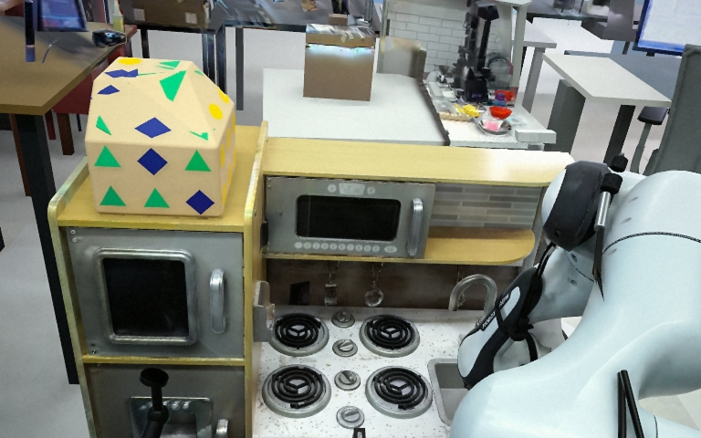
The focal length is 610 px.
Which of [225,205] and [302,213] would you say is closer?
[225,205]

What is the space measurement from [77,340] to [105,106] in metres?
0.38

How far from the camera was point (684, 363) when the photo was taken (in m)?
0.46

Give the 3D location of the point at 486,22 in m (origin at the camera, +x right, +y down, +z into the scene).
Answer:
(0.565, -0.815, 2.544)

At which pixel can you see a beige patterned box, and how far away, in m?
[179,157], 0.834 m

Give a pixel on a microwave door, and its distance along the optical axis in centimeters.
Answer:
(300, 199), 113.3 centimeters

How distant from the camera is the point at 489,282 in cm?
126.0

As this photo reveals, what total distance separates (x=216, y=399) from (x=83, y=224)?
0.39 m

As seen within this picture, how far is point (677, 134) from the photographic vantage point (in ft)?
7.62

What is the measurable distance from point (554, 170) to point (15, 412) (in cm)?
164.9

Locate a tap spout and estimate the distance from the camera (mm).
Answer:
[455, 292], 1253 mm

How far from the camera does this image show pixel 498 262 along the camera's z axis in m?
1.22

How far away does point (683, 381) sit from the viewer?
1.533 feet

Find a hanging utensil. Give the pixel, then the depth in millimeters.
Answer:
(377, 297), 1369 millimeters

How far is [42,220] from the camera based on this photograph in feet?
5.32

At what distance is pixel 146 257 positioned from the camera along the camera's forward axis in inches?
34.98

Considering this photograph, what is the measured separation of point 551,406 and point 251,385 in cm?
70.5

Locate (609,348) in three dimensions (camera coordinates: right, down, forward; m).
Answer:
(0.186, 0.093, 0.442)

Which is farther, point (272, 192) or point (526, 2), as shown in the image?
point (526, 2)

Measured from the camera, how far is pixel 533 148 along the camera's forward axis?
7.795 ft

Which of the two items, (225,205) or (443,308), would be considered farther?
(443,308)

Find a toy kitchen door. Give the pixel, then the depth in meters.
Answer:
[162,285], 0.926 meters
